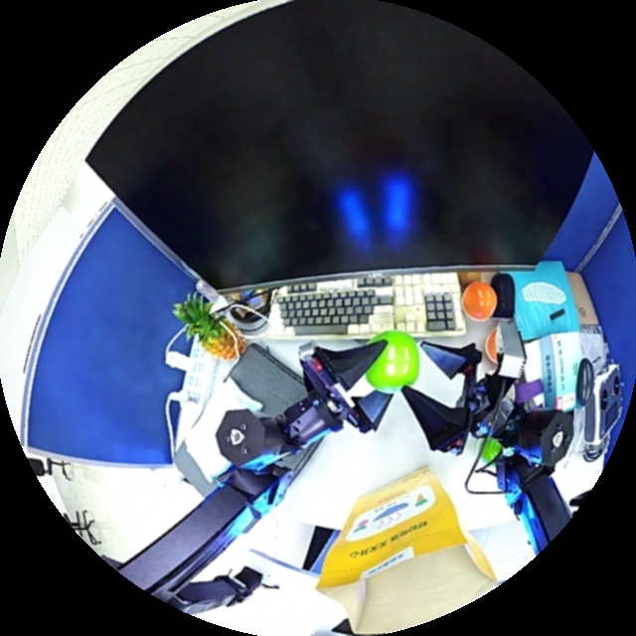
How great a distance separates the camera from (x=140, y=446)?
37.1 centimetres

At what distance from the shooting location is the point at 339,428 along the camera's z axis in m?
0.24

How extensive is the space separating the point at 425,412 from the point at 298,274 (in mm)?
270

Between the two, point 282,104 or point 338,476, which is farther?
point 338,476

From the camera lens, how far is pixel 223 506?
170mm

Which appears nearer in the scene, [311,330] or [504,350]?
[504,350]

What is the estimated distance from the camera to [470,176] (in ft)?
0.52

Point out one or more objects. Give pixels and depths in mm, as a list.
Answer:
- green medicine box [555,356]: 226 mm
- green apple [406,372]: 229 mm
- yellow paper bag [402,554]: 94 mm
- pineapple [216,346]: 464 mm

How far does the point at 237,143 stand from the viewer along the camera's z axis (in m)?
0.16

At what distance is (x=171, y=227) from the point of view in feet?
0.83

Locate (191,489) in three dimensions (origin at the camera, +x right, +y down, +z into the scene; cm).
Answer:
(-90.6, 122.5, 107.5)

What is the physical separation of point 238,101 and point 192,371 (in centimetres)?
59.8

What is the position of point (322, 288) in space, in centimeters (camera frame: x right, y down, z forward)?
(1.0, -6.6, 50.0)

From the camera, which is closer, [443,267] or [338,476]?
[443,267]

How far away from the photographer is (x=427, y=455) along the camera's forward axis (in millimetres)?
331

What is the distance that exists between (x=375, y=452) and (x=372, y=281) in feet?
1.14

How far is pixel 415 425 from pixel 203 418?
0.46m

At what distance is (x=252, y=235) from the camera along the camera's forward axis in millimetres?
275
